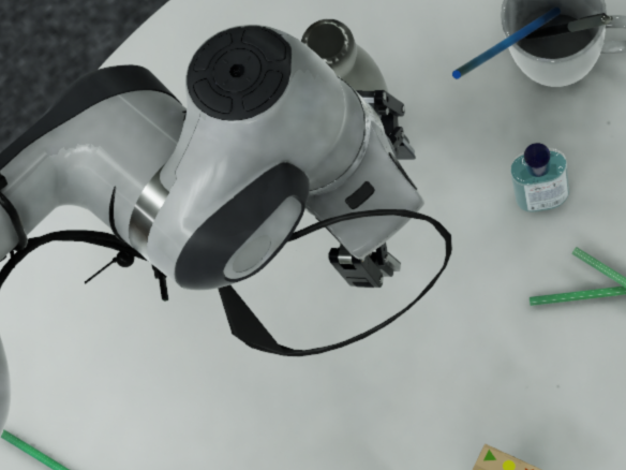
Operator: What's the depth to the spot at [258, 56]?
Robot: 133 cm.
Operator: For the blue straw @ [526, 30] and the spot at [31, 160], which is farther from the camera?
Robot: The blue straw @ [526, 30].
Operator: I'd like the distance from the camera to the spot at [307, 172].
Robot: 140 cm.
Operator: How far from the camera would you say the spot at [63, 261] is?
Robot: 194 cm.
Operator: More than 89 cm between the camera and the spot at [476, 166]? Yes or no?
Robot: Yes.
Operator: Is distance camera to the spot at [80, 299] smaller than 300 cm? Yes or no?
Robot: Yes.
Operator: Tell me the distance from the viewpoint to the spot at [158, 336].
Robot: 191 cm.
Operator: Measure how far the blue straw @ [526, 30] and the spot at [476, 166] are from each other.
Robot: 14 cm.
